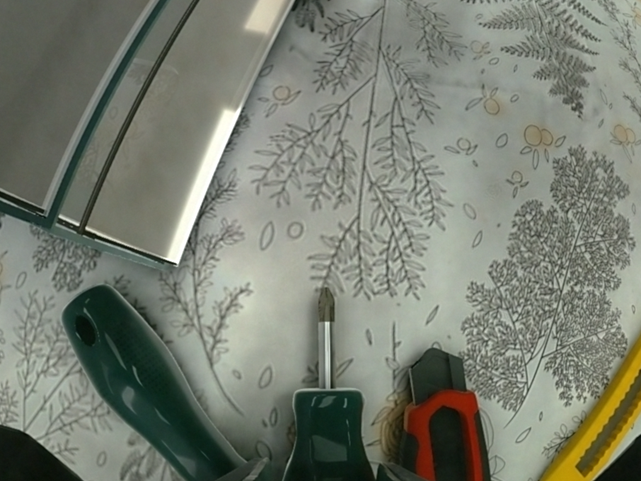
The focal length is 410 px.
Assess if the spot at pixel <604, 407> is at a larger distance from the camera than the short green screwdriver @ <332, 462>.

Yes.

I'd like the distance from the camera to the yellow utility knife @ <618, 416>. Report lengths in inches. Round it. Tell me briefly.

Roughly 6 inches.

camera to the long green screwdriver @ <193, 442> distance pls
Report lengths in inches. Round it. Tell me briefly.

Estimated at 5 inches.

